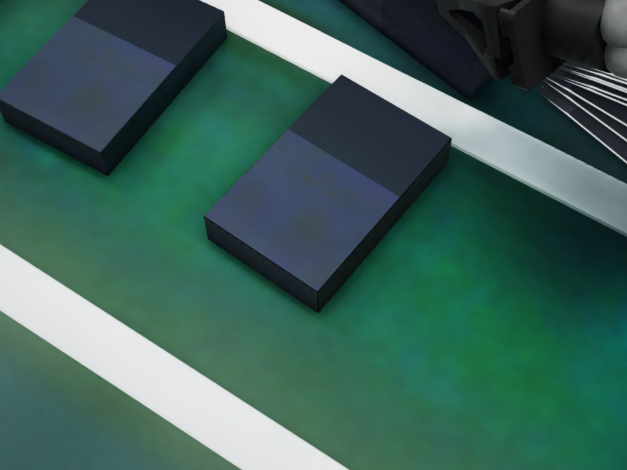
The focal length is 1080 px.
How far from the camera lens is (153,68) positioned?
0.883 metres

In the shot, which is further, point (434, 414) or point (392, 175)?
point (392, 175)

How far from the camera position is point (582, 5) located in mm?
724

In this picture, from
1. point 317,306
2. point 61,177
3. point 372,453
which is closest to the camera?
point 372,453

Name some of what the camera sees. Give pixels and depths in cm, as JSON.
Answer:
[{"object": "dark navy box", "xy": [135, 68], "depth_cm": 88.3}]

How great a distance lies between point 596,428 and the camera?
748 millimetres

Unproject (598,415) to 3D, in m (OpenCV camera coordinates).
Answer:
(0.198, 0.125, 0.753)

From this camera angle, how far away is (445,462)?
0.736 meters

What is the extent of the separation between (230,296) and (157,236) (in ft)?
0.257

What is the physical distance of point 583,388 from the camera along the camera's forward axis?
0.763 m

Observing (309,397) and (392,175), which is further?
(392,175)

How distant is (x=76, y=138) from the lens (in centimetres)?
84.6

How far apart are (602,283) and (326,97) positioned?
25.7 centimetres

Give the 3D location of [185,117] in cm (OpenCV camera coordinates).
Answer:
(-10.6, -9.7, 89.7)

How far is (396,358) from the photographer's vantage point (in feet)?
2.553

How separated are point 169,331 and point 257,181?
0.429 ft

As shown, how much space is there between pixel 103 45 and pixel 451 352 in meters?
0.382

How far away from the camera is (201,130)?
890 millimetres
